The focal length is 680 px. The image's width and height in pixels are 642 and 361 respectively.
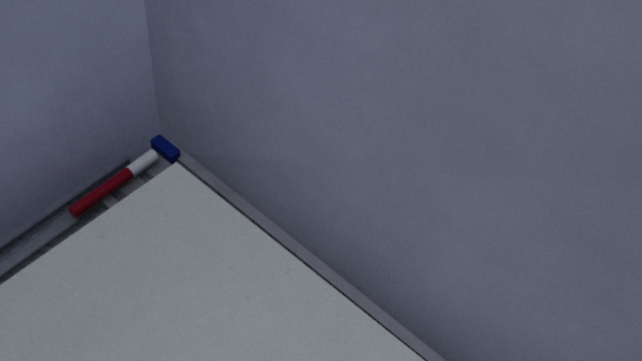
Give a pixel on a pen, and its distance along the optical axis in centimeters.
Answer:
[132,173], 60.6 centimeters

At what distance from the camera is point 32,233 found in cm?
60.7

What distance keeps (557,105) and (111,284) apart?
0.36 meters

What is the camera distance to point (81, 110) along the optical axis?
57.4 centimetres

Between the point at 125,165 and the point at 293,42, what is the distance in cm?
27.8

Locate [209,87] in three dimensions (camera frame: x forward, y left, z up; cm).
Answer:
(56.4, 9.2, 7.7)

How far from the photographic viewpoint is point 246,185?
0.62m

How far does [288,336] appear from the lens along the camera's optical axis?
52.7cm

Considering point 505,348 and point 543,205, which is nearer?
point 543,205

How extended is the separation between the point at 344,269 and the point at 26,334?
0.26m

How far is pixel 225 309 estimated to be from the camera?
535 mm

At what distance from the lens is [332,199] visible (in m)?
0.54

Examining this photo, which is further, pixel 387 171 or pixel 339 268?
pixel 339 268

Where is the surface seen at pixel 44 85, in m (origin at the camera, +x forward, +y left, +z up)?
(0.524, 0.212, 0.073)

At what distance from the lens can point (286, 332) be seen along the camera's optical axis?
0.53 metres

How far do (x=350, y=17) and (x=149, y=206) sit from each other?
0.27m

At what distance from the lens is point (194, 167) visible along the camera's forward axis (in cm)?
63.0

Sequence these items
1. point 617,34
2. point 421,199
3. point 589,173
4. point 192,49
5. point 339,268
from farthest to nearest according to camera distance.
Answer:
1. point 339,268
2. point 192,49
3. point 421,199
4. point 589,173
5. point 617,34
